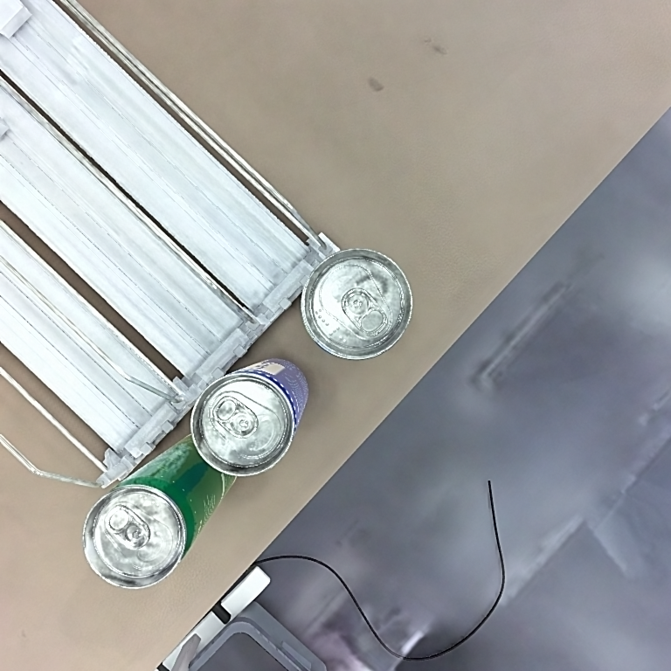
1. Could you estimate how far the green drink can at x=169, y=511 is from the camera, in cm? Tell me briefly.
Roughly 21.9 centimetres.
2. Report the point-to-point distance between the green drink can at x=169, y=511 and the blue water can at x=235, y=428. Answer in cm. Tell me briefly.
Just about 5.4 centimetres.
3. The translucent box at x=245, y=619: how much farther than the white can rack at x=183, y=201, in cm? Answer in a sentence.
It's 75.7 centimetres deeper.
4. Which is closer to where the photo was taken from, pixel x=539, y=465 or the blue water can at x=235, y=428? Tell me briefly.
The blue water can at x=235, y=428, I think.
5. Camera distance of the soda can at x=354, y=307, in cm? Tell me briefly.
Approximately 21.5 centimetres.
